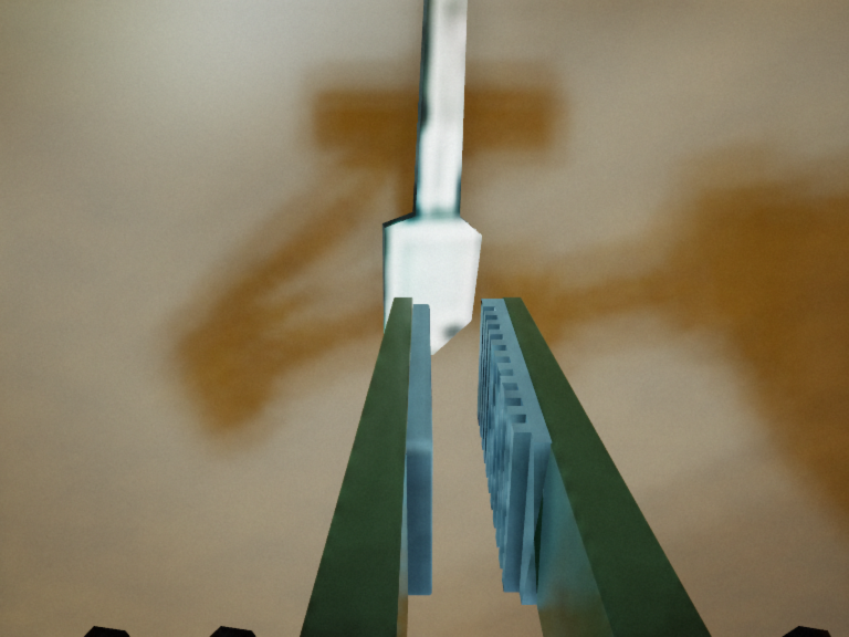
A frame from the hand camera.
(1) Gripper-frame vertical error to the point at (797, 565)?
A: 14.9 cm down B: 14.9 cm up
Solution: A: 14.9 cm down
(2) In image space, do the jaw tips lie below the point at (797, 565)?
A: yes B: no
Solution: B: no
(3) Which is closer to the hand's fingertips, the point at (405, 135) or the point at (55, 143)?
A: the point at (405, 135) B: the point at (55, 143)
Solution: A: the point at (405, 135)
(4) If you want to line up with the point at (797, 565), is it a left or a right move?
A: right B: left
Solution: A: right
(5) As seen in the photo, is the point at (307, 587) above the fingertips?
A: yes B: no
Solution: B: no
